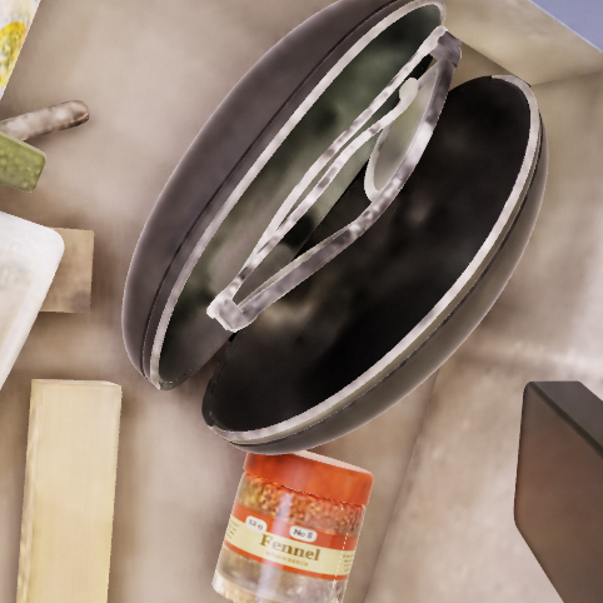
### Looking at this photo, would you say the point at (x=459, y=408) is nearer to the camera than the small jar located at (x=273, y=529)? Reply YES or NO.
NO

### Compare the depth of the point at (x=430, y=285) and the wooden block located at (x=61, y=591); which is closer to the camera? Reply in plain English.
The wooden block located at (x=61, y=591) is nearer the lens.

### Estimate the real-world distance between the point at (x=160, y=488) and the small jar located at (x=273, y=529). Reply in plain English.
I get 4.4 cm.

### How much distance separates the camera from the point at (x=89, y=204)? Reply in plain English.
About 28.9 cm.

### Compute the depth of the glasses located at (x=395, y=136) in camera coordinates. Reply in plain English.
The glasses located at (x=395, y=136) sits about 32.6 cm away.

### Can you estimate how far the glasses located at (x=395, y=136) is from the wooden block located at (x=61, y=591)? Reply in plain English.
Just about 19.0 cm.

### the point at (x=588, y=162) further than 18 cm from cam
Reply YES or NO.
YES

